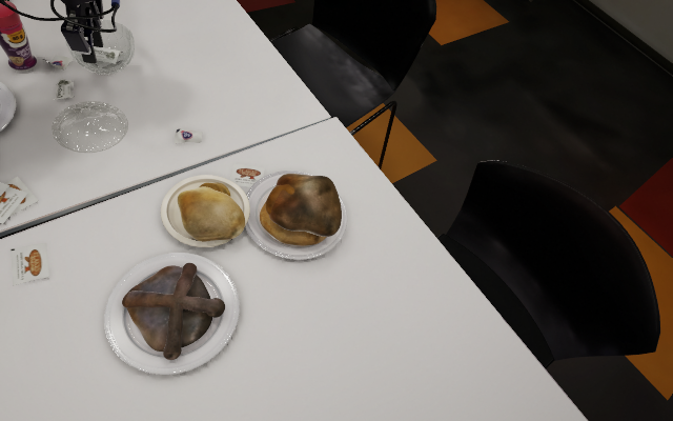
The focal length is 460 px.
the brown pastries at (x=298, y=204)–the bread rolls at (x=220, y=215) distance: 12.3 centimeters
viewer distance to the brown pastries at (x=298, y=204): 73.4 centimeters
the bread rolls at (x=220, y=215) observed depth: 72.0 centimeters
